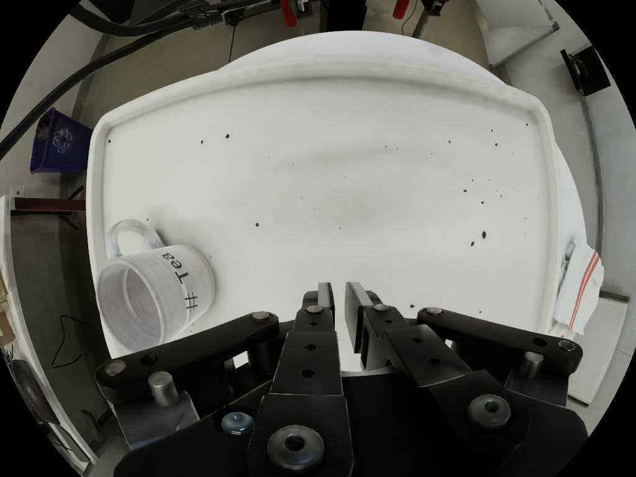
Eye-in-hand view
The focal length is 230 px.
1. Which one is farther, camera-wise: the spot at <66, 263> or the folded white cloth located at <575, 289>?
the spot at <66, 263>
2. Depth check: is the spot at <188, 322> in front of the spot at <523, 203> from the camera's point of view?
yes
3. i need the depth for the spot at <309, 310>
approximately 0.075 meters
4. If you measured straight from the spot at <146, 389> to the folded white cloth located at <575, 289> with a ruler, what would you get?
approximately 0.505 meters
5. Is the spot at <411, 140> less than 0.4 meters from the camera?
yes
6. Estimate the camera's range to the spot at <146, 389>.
approximately 0.033 meters
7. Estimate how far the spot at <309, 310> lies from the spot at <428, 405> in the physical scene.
approximately 0.052 meters
